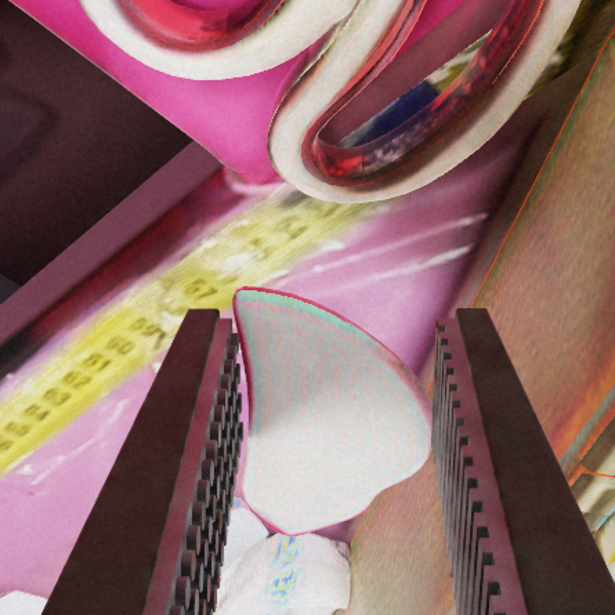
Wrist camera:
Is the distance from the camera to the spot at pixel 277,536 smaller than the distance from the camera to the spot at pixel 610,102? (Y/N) N.
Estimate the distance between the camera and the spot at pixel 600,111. Around 176 mm.
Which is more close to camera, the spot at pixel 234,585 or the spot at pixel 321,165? The spot at pixel 321,165.
